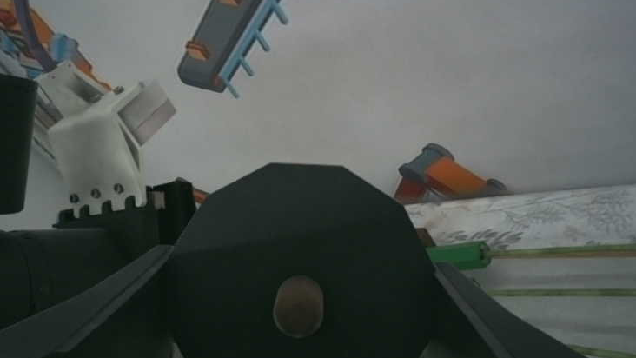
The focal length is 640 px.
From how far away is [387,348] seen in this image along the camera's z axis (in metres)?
0.14

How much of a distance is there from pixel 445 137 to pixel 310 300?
0.48 metres

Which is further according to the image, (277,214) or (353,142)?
(353,142)

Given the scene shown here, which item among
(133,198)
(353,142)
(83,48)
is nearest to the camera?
(133,198)

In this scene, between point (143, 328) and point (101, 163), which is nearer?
point (143, 328)

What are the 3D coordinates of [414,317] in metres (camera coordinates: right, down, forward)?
(0.021, 0.030, 0.139)

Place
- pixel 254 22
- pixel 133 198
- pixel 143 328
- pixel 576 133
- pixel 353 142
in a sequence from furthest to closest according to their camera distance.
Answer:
1. pixel 353 142
2. pixel 254 22
3. pixel 576 133
4. pixel 133 198
5. pixel 143 328

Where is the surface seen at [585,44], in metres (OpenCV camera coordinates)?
(0.195, -0.098, 0.467)

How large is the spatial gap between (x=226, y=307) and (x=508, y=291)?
353mm

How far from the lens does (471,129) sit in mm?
567

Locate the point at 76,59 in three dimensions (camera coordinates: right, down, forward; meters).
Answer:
(-0.264, -0.130, 0.699)

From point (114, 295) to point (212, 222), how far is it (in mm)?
31

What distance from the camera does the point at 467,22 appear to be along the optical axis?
0.49m

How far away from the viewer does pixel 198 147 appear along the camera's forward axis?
0.74 meters

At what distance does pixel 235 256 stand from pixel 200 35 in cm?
49.8

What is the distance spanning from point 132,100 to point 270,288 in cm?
22.9

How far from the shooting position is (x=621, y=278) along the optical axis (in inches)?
17.98

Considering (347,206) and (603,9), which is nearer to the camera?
(347,206)

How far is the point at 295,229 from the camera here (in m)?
0.14

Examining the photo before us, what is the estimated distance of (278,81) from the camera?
61.1 centimetres

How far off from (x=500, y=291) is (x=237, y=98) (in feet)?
1.08

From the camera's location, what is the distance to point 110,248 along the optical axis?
12.79 inches

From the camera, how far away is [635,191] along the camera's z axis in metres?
0.52
